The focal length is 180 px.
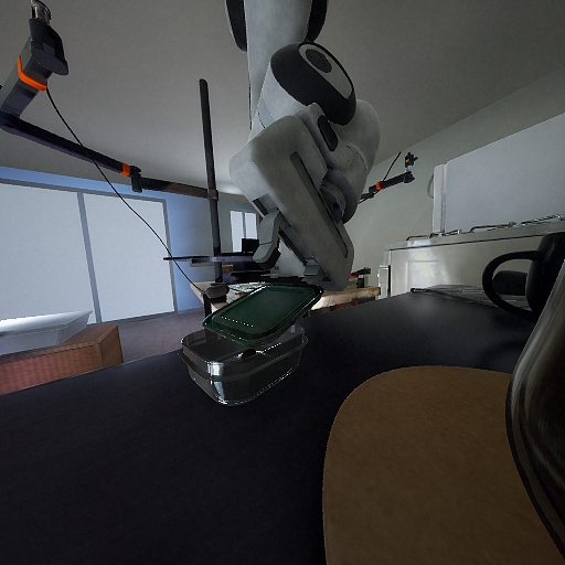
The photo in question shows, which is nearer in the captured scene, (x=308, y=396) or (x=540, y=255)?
(x=308, y=396)

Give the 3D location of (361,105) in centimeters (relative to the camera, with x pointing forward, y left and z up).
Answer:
(23.7, -10.6, 23.7)

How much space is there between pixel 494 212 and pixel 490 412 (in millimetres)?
1625

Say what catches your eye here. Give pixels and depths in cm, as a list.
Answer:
- green rounded rectangular slab (266, 301): 17.1 cm

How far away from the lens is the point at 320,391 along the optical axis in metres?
0.123

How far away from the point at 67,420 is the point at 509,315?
0.488 meters

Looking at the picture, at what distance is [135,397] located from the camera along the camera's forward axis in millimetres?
126

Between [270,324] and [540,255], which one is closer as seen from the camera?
[270,324]

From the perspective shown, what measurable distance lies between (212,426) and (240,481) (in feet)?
0.113

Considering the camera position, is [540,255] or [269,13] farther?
[269,13]

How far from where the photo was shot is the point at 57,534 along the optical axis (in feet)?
0.199

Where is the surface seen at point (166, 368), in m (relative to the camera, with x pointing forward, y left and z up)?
(0.163, 0.107, -0.079)

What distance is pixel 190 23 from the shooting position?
1050 millimetres

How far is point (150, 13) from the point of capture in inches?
39.43

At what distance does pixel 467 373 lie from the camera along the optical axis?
4.66 inches

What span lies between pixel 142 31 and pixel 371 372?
2066 millimetres

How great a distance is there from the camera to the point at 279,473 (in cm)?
7.5

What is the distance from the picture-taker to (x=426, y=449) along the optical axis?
72 mm
